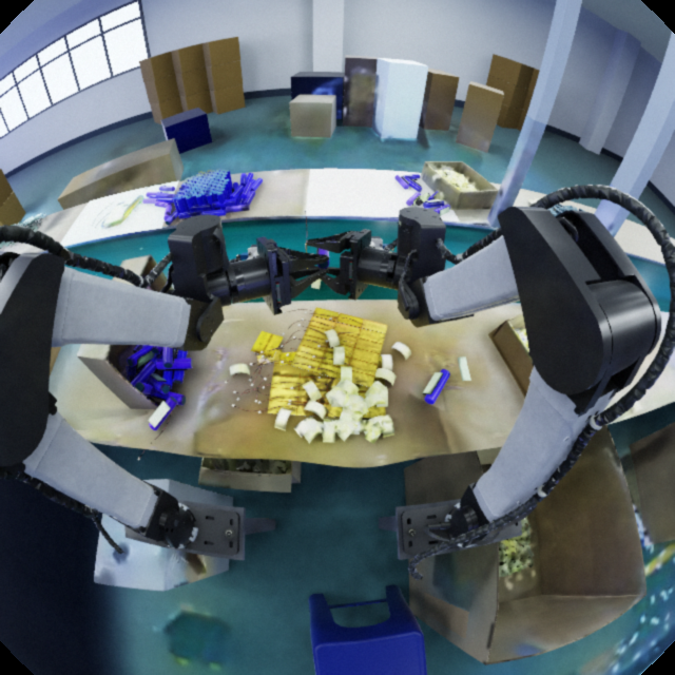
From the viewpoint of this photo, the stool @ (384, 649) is 48.7 centimeters away.
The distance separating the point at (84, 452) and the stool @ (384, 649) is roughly 80.1 centimeters.
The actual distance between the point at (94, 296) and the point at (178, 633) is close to 141.0 centimeters.
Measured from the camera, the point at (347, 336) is 57.9 centimeters away.
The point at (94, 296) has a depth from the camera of 17.9 centimeters.
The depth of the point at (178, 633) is 73.0 centimeters.
